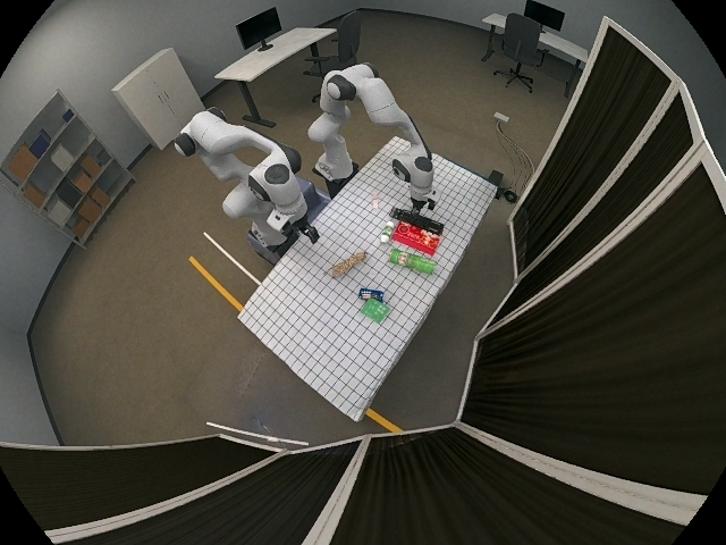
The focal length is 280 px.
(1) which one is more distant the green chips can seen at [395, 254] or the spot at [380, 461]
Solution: The green chips can seen at [395, 254].
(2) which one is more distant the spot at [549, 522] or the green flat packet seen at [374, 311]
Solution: The green flat packet seen at [374, 311].
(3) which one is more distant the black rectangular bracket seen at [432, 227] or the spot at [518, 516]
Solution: The black rectangular bracket seen at [432, 227].
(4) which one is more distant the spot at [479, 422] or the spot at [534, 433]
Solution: The spot at [479, 422].
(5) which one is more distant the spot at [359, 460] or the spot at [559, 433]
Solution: The spot at [359, 460].
